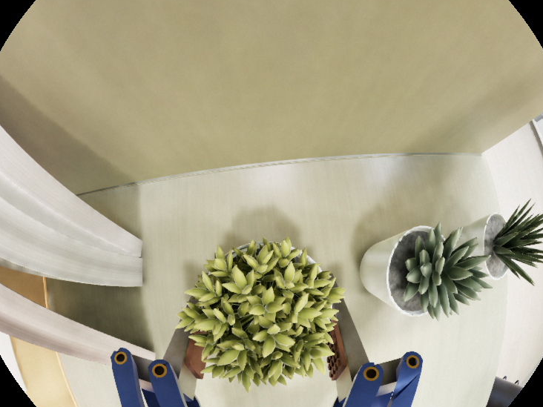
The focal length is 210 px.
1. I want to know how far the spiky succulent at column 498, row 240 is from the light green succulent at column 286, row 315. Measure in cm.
18.2 cm
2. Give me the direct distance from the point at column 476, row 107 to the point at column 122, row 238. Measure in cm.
29.3 cm
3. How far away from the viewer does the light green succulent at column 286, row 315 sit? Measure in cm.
6.3 cm
